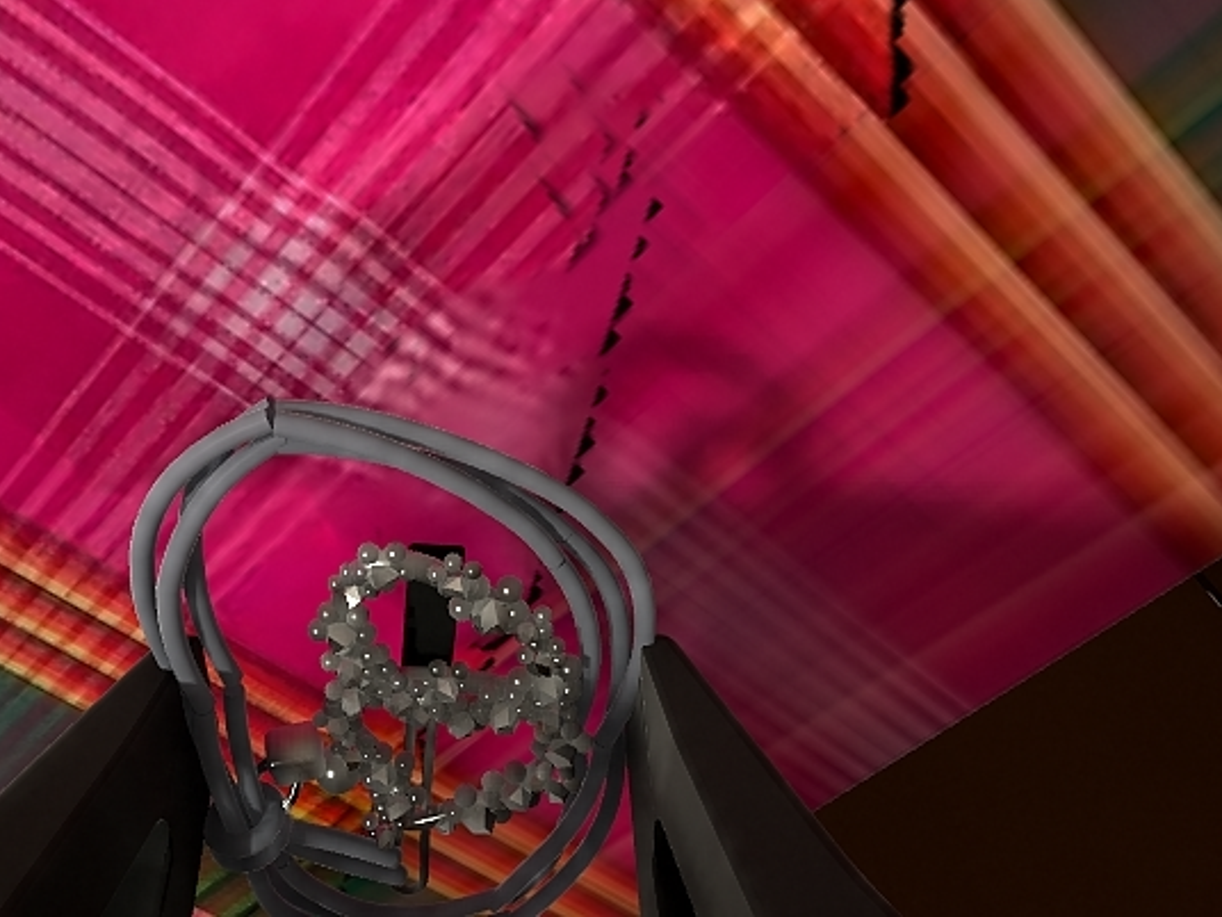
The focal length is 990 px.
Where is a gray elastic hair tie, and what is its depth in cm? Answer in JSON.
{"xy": [235, 831], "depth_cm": 8.8}
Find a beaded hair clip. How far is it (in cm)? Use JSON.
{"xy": [561, 740], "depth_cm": 8.9}
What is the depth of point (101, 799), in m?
0.066
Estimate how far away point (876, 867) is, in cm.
79.1
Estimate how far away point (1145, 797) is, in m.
0.671
